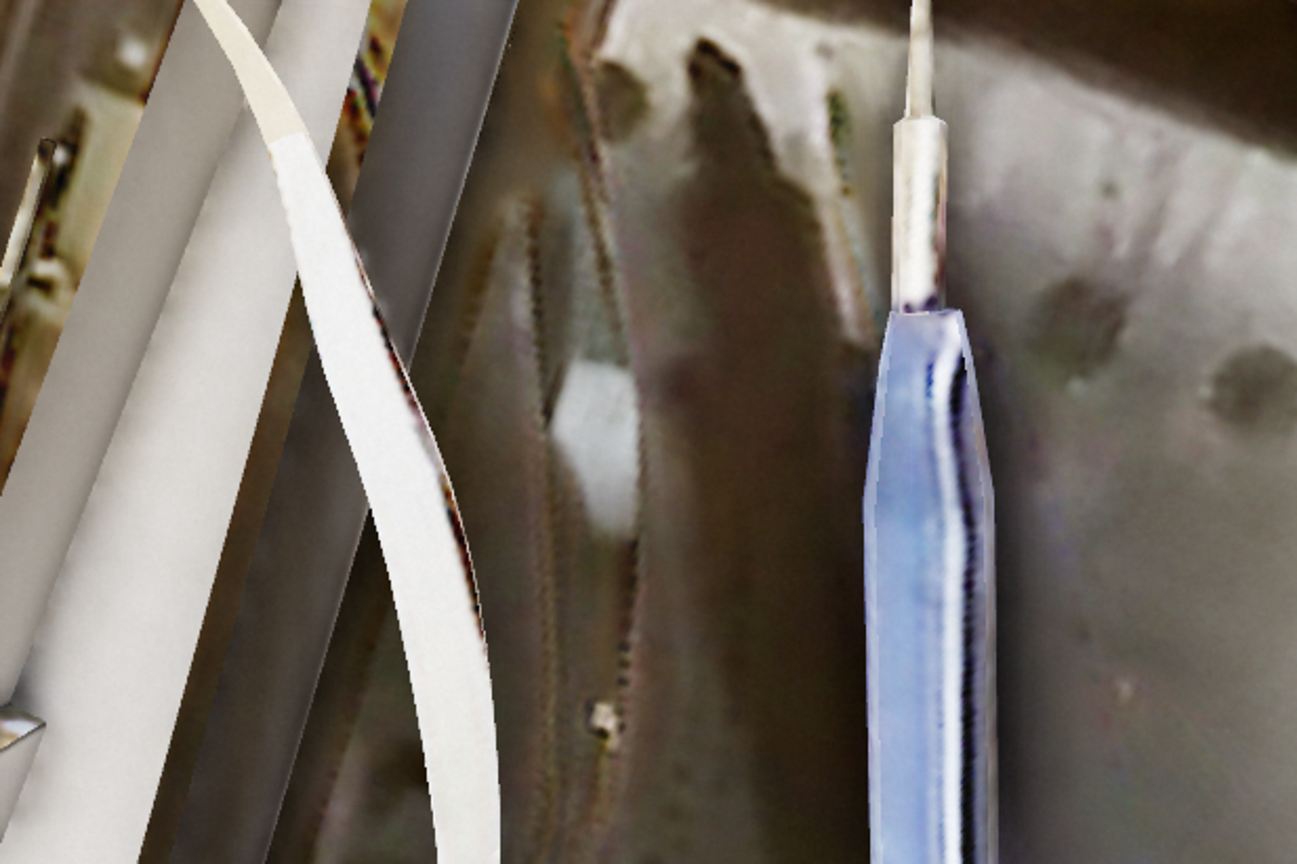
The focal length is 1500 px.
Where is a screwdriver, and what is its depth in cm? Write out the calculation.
Location: (936, 511)
Edges: (868, 461), (987, 459)
Size in the image = sqrt((987 - 868)^2 + (461 - 459)^2) = 119 px
Physical size ≈ 1.2 cm
Depth = focal length * physical size / size in the image = 1500 * 1.2 / 119 = 15.1 cm
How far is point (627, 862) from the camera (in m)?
0.172
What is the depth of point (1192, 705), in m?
0.164
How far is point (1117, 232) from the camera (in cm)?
15.4
